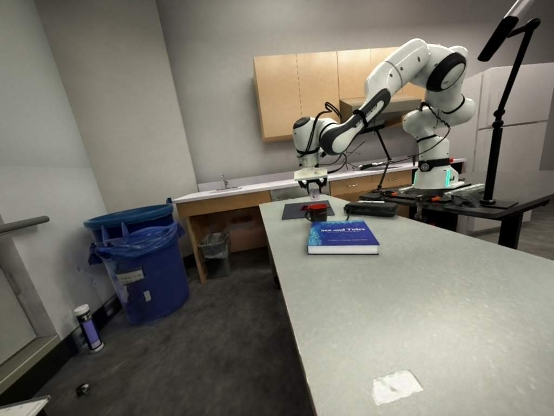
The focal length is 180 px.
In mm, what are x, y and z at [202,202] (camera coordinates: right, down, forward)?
(-698, -53, 1664)

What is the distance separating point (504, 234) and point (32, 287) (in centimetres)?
312.8

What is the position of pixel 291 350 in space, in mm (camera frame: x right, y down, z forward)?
(87, 831, 1038)

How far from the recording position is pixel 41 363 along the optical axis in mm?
1017

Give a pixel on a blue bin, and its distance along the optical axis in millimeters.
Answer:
(137,239), 1237 millimeters

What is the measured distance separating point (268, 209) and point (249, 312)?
2.641 ft

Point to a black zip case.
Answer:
[360, 209]

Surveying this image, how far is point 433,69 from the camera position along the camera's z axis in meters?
0.567

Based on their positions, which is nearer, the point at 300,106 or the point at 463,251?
the point at 463,251

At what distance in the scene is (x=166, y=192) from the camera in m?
1.968

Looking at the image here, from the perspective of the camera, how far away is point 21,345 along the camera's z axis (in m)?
1.024

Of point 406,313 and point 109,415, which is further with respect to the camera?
point 109,415

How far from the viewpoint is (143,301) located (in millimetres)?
1333

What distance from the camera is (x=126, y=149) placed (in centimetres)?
170.1

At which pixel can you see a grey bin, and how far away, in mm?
(217,246), 1771 mm

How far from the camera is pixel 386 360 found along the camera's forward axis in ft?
0.821

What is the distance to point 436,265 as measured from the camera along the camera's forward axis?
437 mm

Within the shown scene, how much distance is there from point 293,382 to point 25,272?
1617 millimetres

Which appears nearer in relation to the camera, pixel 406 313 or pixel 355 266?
pixel 406 313

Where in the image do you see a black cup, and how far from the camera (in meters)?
(316, 216), 0.820 meters

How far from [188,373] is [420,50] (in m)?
1.735
